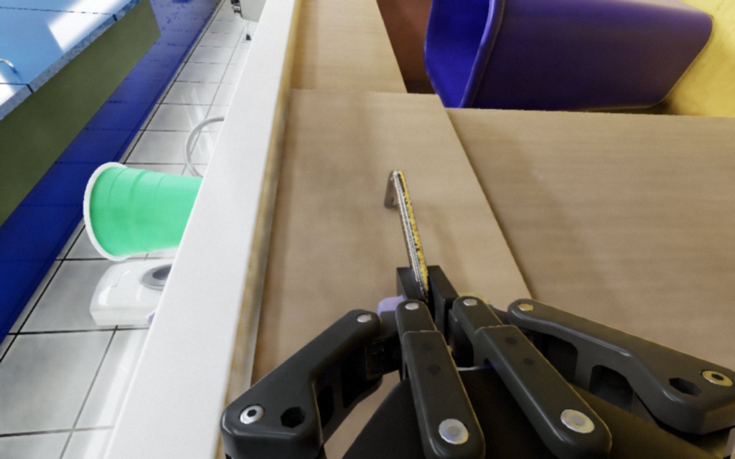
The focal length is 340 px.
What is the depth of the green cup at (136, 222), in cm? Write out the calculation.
True size ≈ 7.9 cm
Endpoints: (131, 255), (146, 170)
Apparent size = √((146 − 131)² + (255 − 170)²) = 86 px
Distance from the camera = focal length × true size / apparent size = 340 × 7.9 / 86 = 31.2 cm
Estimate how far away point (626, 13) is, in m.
0.63
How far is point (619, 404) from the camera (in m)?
0.10
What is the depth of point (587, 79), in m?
0.70
